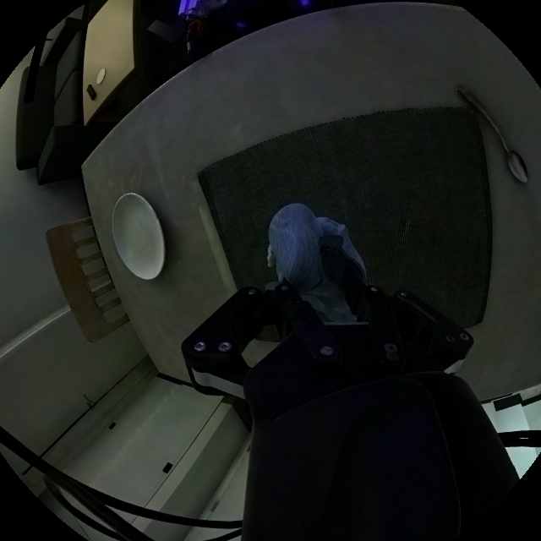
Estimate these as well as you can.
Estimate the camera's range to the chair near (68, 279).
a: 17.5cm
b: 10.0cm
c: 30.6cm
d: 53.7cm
d
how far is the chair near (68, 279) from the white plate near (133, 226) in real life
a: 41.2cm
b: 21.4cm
a
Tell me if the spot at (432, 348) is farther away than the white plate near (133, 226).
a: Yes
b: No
b
